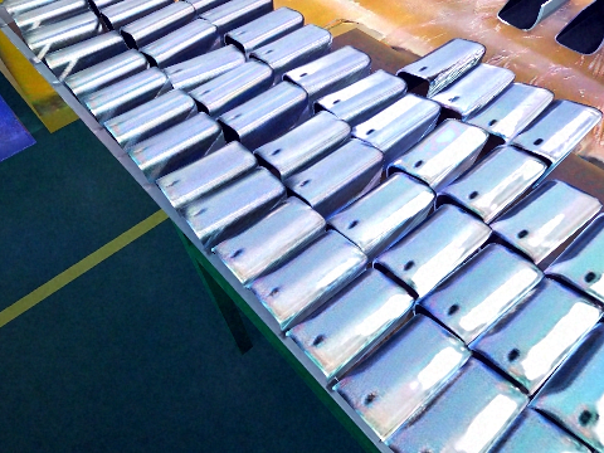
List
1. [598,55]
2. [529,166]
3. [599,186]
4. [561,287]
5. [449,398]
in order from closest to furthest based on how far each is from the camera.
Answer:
[449,398] < [561,287] < [529,166] < [599,186] < [598,55]

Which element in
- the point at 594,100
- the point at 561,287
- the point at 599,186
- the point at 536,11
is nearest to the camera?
the point at 561,287

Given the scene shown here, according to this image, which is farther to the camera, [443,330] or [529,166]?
[529,166]

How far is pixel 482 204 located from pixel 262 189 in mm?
139

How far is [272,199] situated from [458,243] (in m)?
0.120

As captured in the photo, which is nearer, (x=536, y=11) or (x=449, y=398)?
(x=449, y=398)

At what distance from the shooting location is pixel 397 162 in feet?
1.072

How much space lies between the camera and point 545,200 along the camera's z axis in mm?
296

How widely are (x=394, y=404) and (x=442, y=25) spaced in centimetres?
37.6

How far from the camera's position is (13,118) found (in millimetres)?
1452

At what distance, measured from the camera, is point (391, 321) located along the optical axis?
0.257m

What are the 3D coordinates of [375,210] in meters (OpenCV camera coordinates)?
(0.046, -0.010, 0.300)

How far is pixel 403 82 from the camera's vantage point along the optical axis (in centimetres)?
36.6

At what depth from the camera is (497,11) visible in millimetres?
470

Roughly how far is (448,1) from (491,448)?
1.406 ft

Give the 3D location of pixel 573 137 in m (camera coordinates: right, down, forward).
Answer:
(0.185, -0.060, 0.322)

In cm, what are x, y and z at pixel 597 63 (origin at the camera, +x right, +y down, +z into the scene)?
(26.0, -14.4, 41.5)

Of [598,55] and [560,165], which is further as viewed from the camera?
[598,55]

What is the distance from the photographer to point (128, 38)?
460 mm

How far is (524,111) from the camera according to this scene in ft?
1.112

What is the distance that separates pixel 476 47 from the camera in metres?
0.383

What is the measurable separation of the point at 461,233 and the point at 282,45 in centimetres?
22.7

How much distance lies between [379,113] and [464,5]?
8.48 inches
